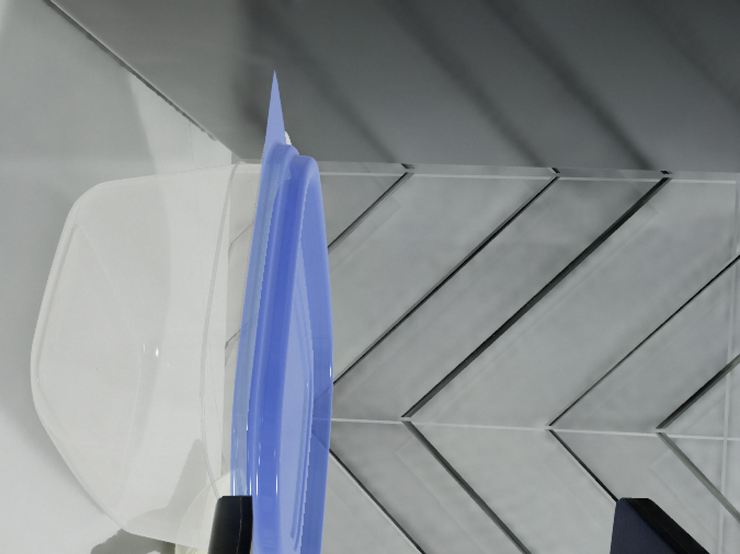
The blue plastic lid seen at x=266, y=381 right of the gripper?
No.
The blue plastic lid seen at x=266, y=381 — how far ahead of the fingertips along the approach axis?
2.3 cm.
Lining up with the surface at x=25, y=237 — what's the left/right and up/down move for the gripper?
Left: 9.5 cm, then up: 4.7 cm.
